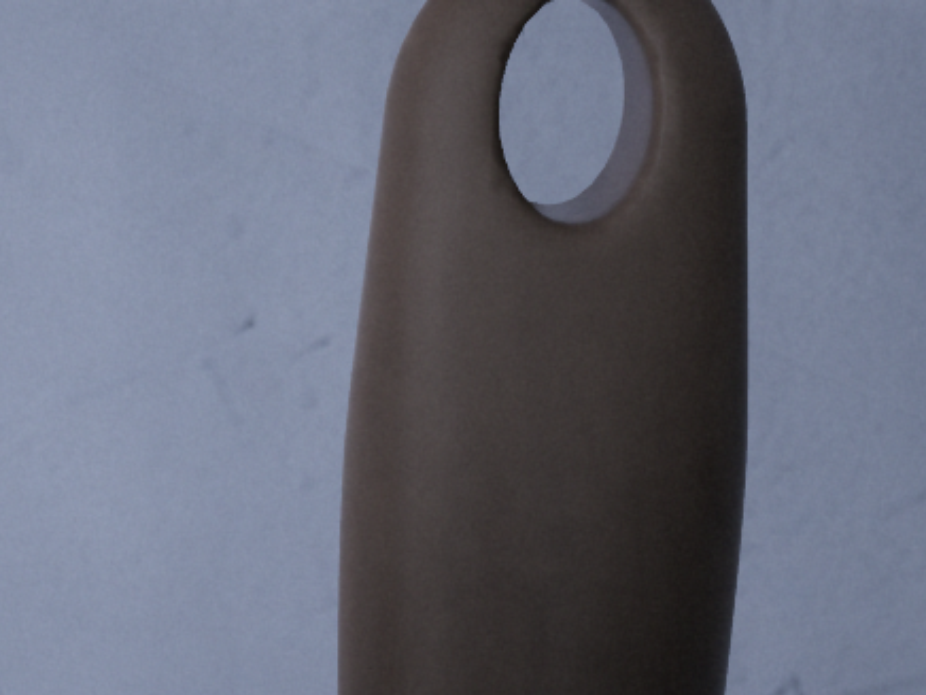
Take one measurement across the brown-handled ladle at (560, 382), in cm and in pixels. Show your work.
Physical size ≈ 2.3 cm
Opposite edges: (350, 382), (747, 382)
Size in the image = 747 − 350 = 397 px
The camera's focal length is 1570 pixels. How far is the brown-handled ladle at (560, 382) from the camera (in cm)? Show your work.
Distance = focal length × physical size ÷ size in the image = 1570 × 2.3 ÷ 397 = 9.1 cm
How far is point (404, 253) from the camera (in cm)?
8.7
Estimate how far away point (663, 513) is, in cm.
8.7
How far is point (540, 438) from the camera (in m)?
0.09
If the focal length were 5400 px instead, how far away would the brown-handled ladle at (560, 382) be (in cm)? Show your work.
Distance = focal length × physical size ÷ size in the image = 5400 × 2.3 ÷ 397 = 31.3 cm
